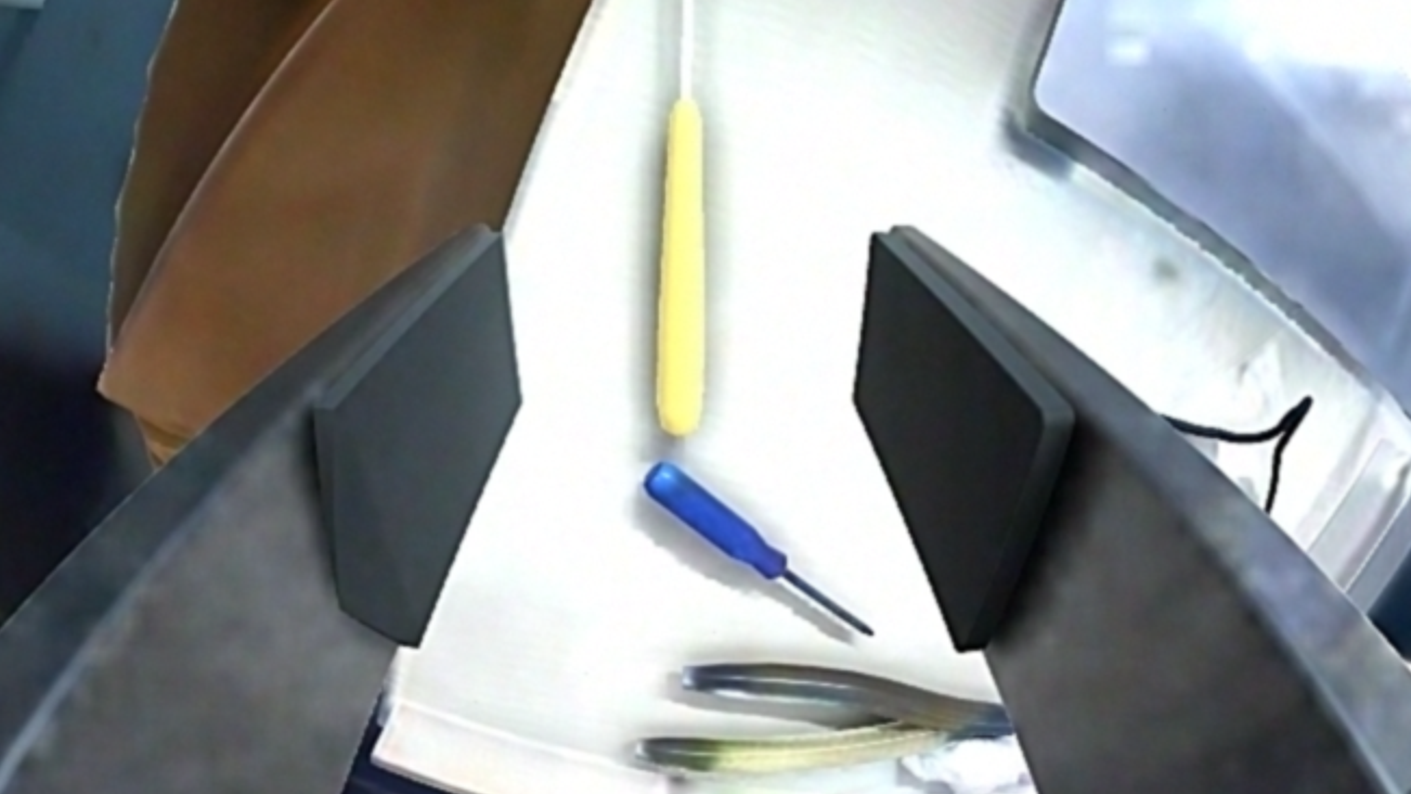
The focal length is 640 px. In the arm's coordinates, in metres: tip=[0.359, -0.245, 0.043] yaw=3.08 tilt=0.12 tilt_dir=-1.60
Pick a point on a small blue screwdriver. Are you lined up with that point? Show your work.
Small blue screwdriver: at (703, 515)
Spot straight below the gripper: (690, 254)
Offset right in the picture ≈ 0.004 m
Offset up in the picture ≈ -0.070 m
Picture right, in the arm's axes = (cos(yaw), sin(yaw)) = (cos(3.08), sin(3.08)) = (-0.998, 0.062)
Picture up, in the arm's axes = (-sin(yaw), cos(yaw)) = (-0.062, -0.998)
Move = offset right * picture right + offset up * picture up = 0.004 * (-0.998, 0.062) + (-0.070) * (-0.062, -0.998) = (0.000, 0.070) m
Target = tip + move = (0.359, -0.245) + (0.000, 0.070) = (0.359, -0.175) m
Distance to move = sqrt(0.000^2 + 0.070^2) = 0.070 m
Lined up (within 0.02 m)? 0.070 >= 0.02, so no
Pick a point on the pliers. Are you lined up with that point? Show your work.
Pliers: at (924, 727)
Spot straight below the gripper: (690, 254)
Offset right in the picture ≈ 0.090 m
Offset up in the picture ≈ -0.178 m
Picture right, in the arm's axes = (cos(yaw), sin(yaw)) = (cos(3.08), sin(3.08)) = (-0.998, 0.062)
Picture up, in the arm's axes = (-sin(yaw), cos(yaw)) = (-0.062, -0.998)
Move = offset right * picture right + offset up * picture up = 0.090 * (-0.998, 0.062) + (-0.178) * (-0.062, -0.998) = (-0.079, 0.183) m
Target = tip + move = (0.359, -0.245) + (-0.079, 0.183) = (0.280, -0.062) m
Distance to move = sqrt((-0.079)^2 + 0.183^2) = 0.199 m
Lined up (within 0.02 m)? 0.199 >= 0.02, so no
